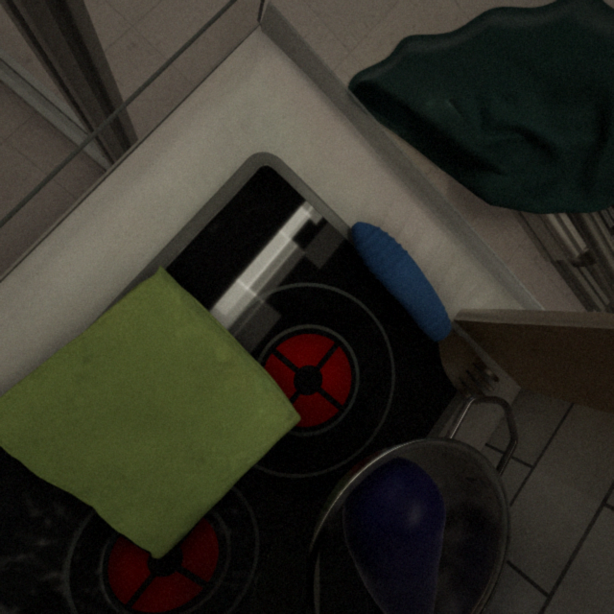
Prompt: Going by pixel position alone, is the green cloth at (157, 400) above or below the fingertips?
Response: Above.

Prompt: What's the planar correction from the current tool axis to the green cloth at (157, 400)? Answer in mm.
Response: 70 millimeters to the left; 55 millimeters up.

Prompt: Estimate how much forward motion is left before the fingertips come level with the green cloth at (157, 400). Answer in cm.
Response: 2.4 centimeters.

